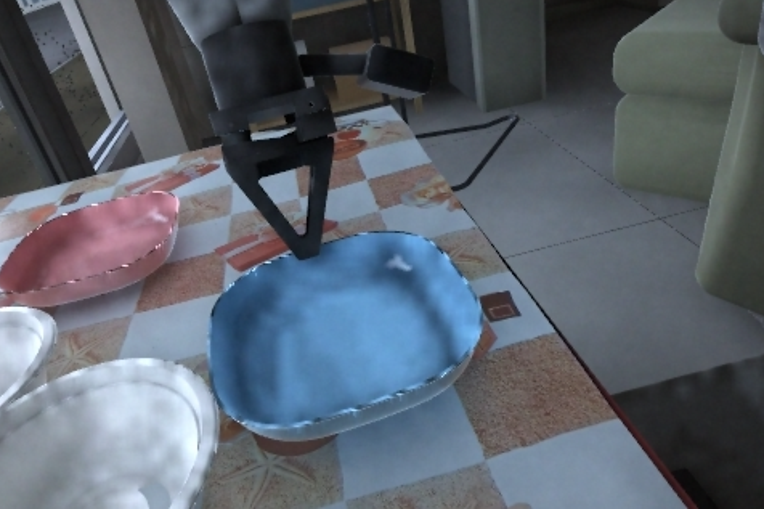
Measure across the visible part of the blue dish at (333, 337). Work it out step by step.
Actual span ≈ 14.7 cm
Edge pixels: (208, 378), (473, 290)
Span in the image = √((473 - 208)² + (378 - 290)²) = 279 px
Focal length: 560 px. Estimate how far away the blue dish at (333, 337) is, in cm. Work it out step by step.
Depth = focal length × actual span / span in the image = 560 × 14.7 / 279 = 29.5 cm
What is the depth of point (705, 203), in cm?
136.8
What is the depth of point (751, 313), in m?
1.032
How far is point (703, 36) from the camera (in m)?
1.175
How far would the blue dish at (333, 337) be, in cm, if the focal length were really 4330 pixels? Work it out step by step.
Depth = focal length × actual span / span in the image = 4330 × 14.7 / 279 = 228.1 cm
